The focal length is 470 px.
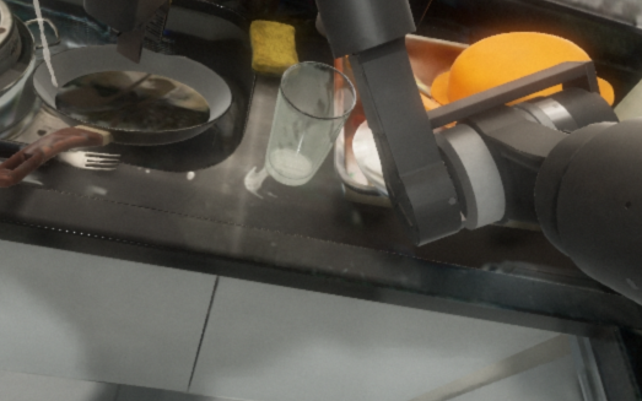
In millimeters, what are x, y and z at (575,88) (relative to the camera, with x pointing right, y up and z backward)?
(187, 83, -346)

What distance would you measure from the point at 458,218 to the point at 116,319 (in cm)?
56.4

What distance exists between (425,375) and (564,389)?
260mm

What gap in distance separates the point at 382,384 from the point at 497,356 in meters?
0.268

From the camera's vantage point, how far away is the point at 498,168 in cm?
31.6

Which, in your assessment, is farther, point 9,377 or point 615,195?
point 9,377

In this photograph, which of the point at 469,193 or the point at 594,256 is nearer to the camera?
the point at 594,256

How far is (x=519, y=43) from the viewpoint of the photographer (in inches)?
23.53

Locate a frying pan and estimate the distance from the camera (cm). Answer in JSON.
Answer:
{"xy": [167, 85], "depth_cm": 75.3}

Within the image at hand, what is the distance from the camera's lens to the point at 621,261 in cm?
18.3

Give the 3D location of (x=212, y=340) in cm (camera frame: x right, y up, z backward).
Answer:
(-17.3, -22.1, -75.1)

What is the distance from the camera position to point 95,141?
1.716 ft

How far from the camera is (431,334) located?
66.9 centimetres

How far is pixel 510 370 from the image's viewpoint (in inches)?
30.49

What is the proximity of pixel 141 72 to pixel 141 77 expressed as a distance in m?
0.019

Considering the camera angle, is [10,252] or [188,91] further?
[188,91]

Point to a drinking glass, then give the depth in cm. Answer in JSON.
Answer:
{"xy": [324, 102], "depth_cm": 50.4}

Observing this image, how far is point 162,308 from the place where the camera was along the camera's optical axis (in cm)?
64.3

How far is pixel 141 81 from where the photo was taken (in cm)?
73.9
